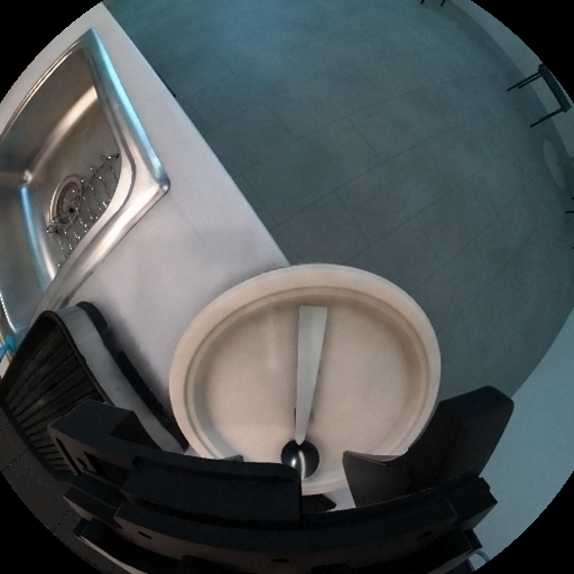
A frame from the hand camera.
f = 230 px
estimated 3D distance, the silver spoon at pixel (x=312, y=349) to the spot at pixel (x=342, y=270) (millimetres): 59
the spot at pixel (x=304, y=270) camera distance (millimetres): 142
3D dist the spot at pixel (x=176, y=72) to the spot at pixel (x=460, y=241) (millimetres): 1925
the spot at pixel (x=154, y=205) depth (from camera) (millimetres): 169
depth to the silver spoon at pixel (x=312, y=349) (millimetres): 159
far object the spot at pixel (x=460, y=241) vs the spot at pixel (x=342, y=270): spot at pixel (x=460, y=241)
camera range to the spot at pixel (x=466, y=369) (millimetres): 1114
